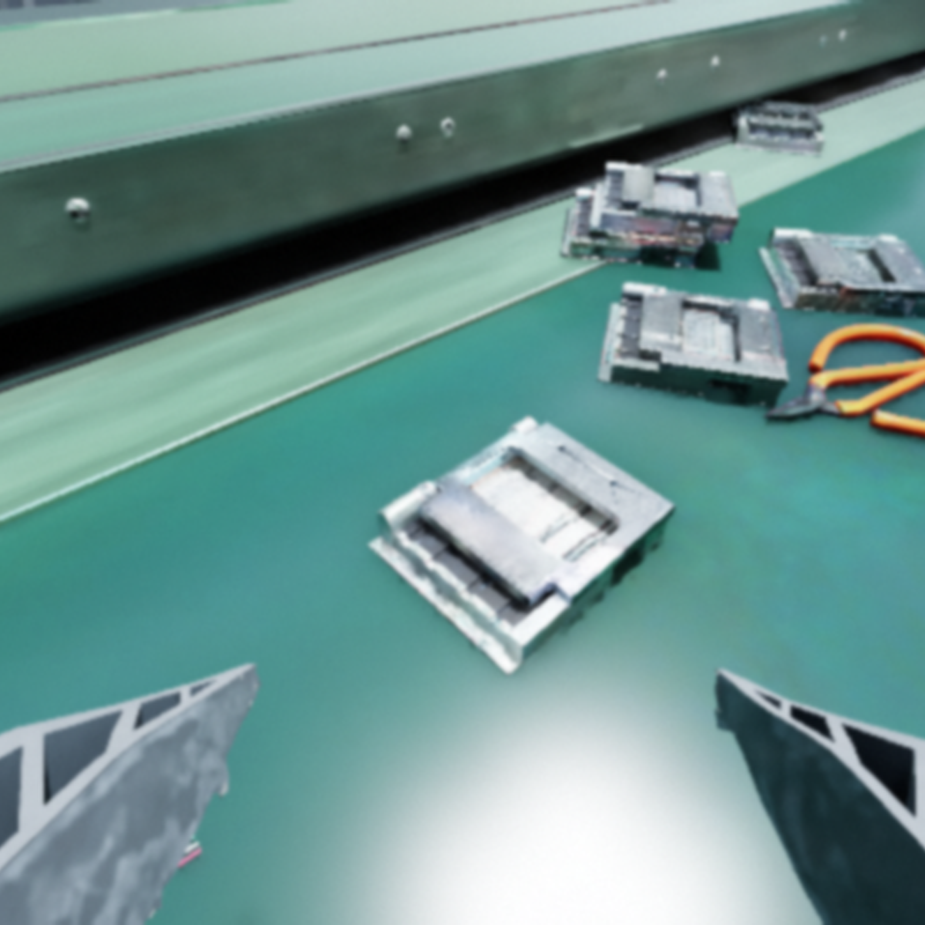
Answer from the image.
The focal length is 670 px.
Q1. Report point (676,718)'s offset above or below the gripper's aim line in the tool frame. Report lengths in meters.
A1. down by 0.049 meters

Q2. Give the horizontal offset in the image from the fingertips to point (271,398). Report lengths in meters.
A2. left by 0.104 meters

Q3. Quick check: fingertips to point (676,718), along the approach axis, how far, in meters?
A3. 0.081 meters

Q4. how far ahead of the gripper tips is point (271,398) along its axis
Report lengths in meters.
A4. 0.208 meters

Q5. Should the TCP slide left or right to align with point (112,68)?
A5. left

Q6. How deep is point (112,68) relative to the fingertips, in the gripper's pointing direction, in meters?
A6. 0.310 meters

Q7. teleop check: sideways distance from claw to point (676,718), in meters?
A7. right by 0.058 meters

